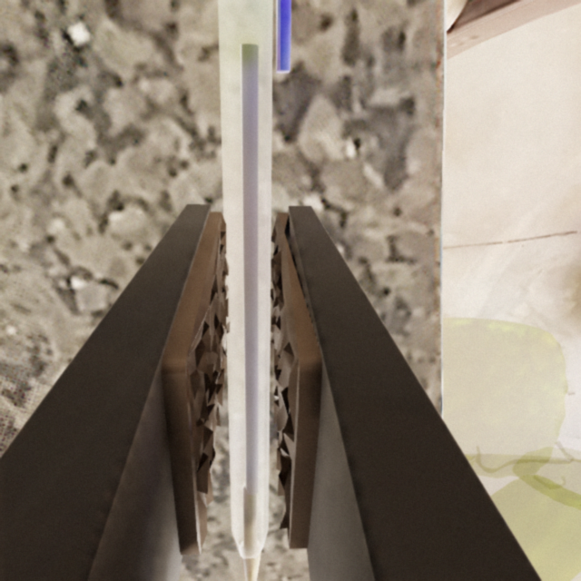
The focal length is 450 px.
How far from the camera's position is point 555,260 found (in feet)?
3.09

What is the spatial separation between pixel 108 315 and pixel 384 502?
0.03 metres

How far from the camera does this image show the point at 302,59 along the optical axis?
11.4 centimetres

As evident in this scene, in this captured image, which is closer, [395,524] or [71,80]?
[395,524]

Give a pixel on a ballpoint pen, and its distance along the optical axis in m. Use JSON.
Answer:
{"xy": [243, 182], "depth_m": 0.072}

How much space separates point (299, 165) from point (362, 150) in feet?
0.06

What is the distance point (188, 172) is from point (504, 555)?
0.11m

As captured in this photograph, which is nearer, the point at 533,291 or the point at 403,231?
the point at 403,231

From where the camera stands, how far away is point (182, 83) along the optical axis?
0.371 feet

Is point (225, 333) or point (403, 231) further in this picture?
point (403, 231)

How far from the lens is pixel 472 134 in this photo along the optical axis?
0.85m

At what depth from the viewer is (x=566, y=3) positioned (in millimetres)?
329

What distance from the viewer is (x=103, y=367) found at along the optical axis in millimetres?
35

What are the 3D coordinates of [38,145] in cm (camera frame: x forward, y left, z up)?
(11.4, 6.3, 3.6)

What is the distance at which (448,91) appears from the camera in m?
0.82

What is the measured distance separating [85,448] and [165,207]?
0.10 metres

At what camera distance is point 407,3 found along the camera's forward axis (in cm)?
11.2

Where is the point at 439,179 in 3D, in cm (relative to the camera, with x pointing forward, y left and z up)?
(12.7, -4.2, 3.1)
